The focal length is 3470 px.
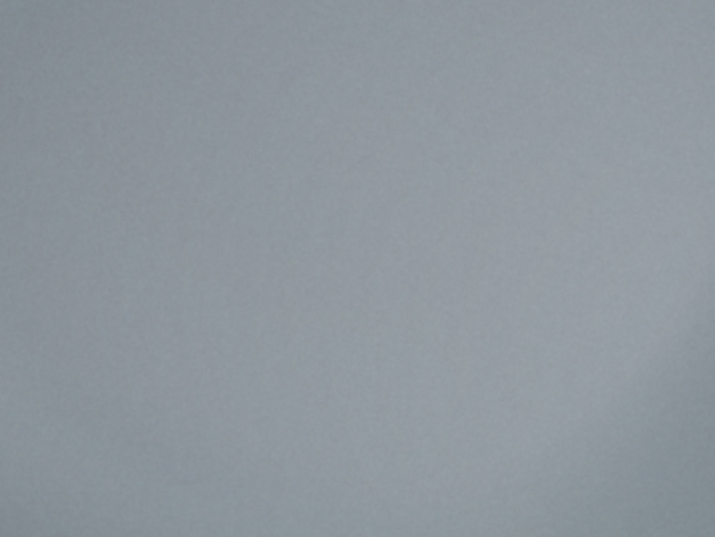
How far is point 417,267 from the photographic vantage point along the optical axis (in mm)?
495

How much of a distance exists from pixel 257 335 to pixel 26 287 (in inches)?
1.42

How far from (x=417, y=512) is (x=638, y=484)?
3.1cm

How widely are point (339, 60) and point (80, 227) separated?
0.045 metres

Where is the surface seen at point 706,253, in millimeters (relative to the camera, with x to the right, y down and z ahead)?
(49, -2, 487)

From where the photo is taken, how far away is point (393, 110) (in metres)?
0.504

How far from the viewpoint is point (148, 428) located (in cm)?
49.5

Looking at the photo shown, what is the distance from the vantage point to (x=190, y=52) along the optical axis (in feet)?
1.687

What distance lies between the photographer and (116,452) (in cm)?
49.5

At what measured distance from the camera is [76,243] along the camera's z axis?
507 mm

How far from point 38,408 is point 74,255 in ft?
0.078

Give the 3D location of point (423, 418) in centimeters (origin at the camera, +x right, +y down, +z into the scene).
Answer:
(0.9, 2.1, 48.7)

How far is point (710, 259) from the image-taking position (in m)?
0.487

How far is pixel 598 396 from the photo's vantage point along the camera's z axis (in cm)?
48.3

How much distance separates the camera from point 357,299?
1.624ft

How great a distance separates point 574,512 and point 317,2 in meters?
0.089

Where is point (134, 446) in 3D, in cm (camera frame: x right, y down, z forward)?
(-3.2, 2.5, 49.4)

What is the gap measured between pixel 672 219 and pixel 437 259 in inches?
1.33
